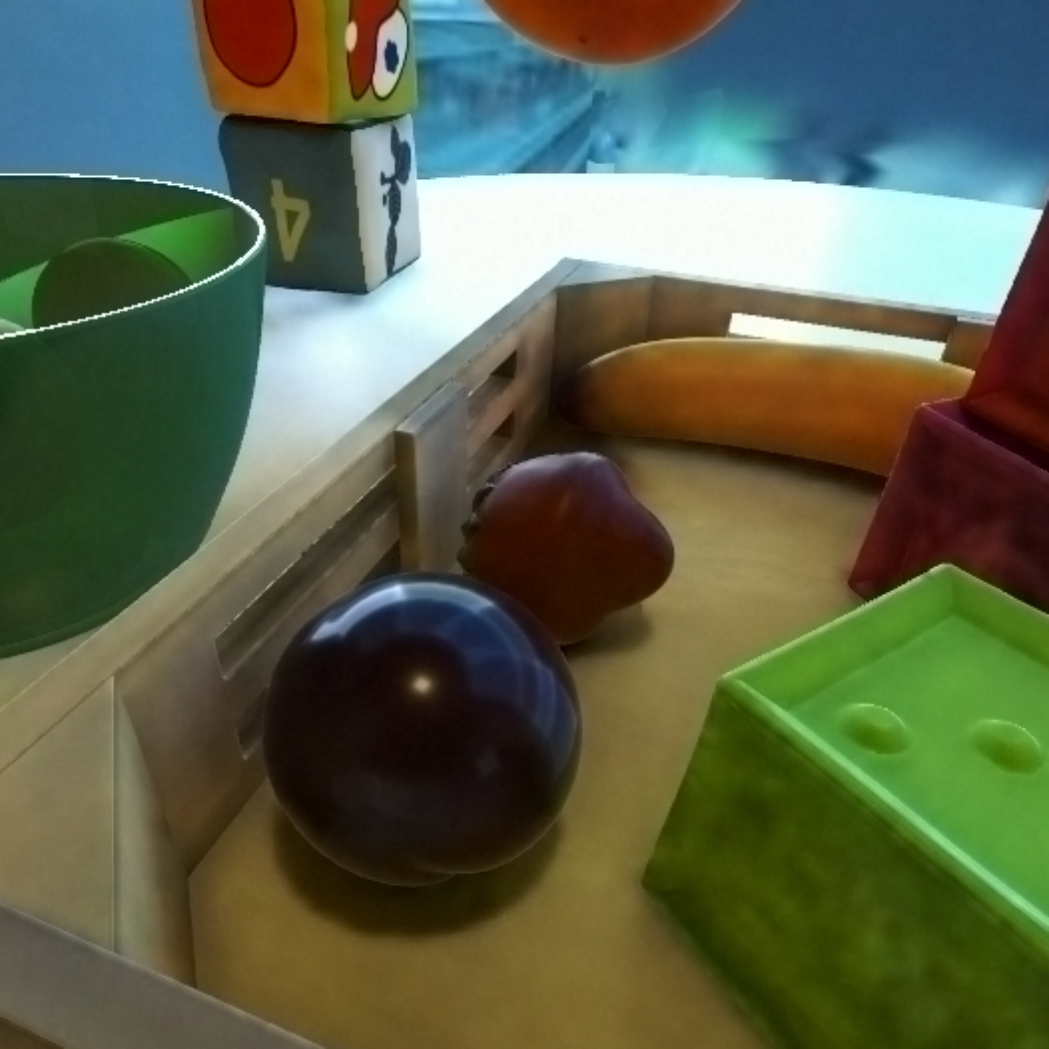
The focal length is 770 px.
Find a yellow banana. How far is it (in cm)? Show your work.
Pixel: (798, 397)
Endpoints: (754, 448), (771, 339)
Apparent size = √((771 − 754)² + (448 − 339)²) = 110 px
Actual size ≈ 3.7 cm
Distance from the camera = focal length × actual size / apparent size = 770 × 3.7 / 110 = 25.9 cm
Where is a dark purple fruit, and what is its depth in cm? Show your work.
Pixel: (429, 734)
Endpoints: (265, 766), (578, 688)
Apparent size = √((578 − 265)² + (766 − 688)²) = 323 px
Actual size ≈ 5.0 cm
Distance from the camera = focal length × actual size / apparent size = 770 × 5.0 / 323 = 11.9 cm
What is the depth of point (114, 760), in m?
0.095
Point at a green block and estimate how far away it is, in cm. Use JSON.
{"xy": [874, 916], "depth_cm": 9.4}
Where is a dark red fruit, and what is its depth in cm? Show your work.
Pixel: (577, 511)
Endpoints: (501, 468), (611, 613)
Apparent size = √((611 − 501)² + (613 − 468)²) = 182 px
Actual size ≈ 4.3 cm
Distance from the camera = focal length × actual size / apparent size = 770 × 4.3 / 182 = 18.2 cm
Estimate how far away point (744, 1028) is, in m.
0.119
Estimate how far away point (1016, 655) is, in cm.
11.4
